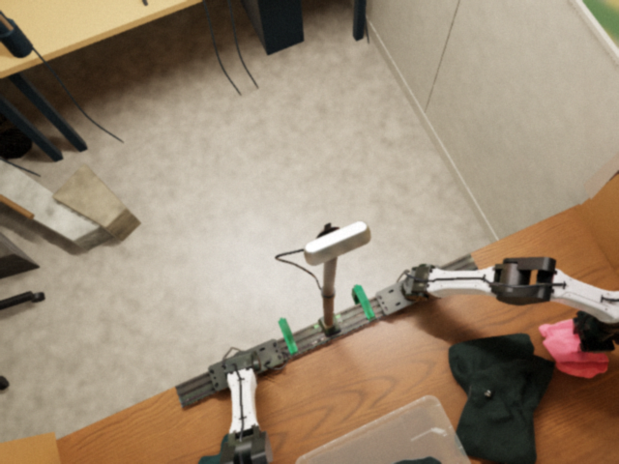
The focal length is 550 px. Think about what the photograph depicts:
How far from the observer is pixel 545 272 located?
1168mm

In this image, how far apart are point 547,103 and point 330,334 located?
910mm

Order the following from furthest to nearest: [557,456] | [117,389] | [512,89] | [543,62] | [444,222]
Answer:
[444,222], [117,389], [512,89], [543,62], [557,456]

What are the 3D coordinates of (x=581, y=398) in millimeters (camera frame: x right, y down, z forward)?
(725, 444, 1468)

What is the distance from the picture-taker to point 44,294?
2.35 metres

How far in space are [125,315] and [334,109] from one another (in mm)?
1326

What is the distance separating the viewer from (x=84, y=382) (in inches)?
88.92

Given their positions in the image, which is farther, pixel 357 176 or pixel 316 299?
pixel 357 176

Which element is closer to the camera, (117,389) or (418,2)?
(418,2)

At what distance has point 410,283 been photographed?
1.46m

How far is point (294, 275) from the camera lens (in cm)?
236.5

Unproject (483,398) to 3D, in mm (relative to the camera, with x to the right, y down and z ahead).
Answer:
(447, 430, 1419)

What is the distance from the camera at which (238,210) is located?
8.106ft

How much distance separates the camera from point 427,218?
2423mm

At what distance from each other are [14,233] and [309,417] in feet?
5.67

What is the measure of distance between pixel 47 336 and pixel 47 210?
1.755ft

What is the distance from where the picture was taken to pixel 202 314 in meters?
2.33
